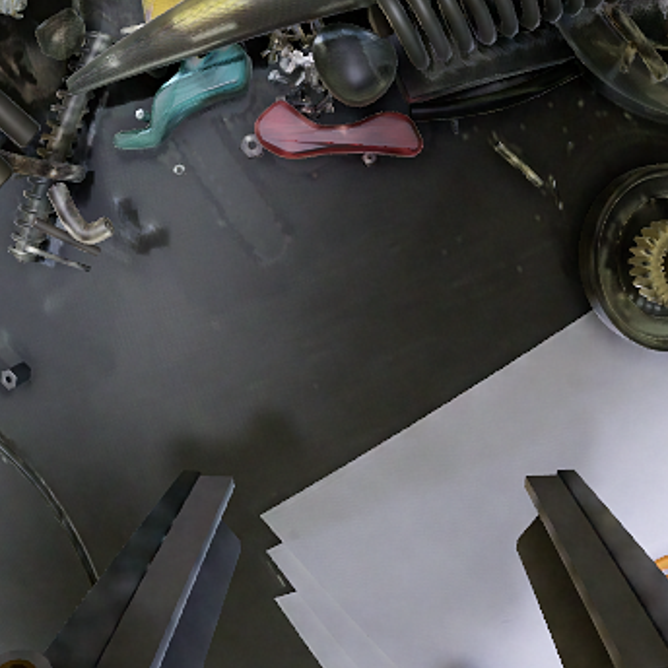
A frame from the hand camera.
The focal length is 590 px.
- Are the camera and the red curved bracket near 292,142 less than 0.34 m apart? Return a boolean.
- True
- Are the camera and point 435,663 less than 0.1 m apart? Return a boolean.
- False
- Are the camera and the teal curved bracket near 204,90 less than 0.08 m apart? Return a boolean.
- False
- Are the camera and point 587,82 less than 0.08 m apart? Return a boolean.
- False
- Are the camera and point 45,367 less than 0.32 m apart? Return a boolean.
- True
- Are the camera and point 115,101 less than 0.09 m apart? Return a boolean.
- False
